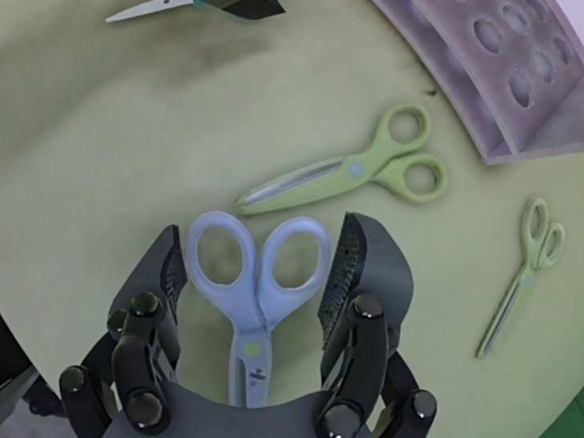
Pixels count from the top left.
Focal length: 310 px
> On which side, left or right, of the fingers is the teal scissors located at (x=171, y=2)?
left
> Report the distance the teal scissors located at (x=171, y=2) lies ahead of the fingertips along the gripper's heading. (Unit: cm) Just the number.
12
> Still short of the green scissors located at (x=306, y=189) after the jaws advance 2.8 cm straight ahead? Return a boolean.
true
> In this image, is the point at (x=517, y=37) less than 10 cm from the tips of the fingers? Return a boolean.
false
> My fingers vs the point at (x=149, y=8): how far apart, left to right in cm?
left by 8
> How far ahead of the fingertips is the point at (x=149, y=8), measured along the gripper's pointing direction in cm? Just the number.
12
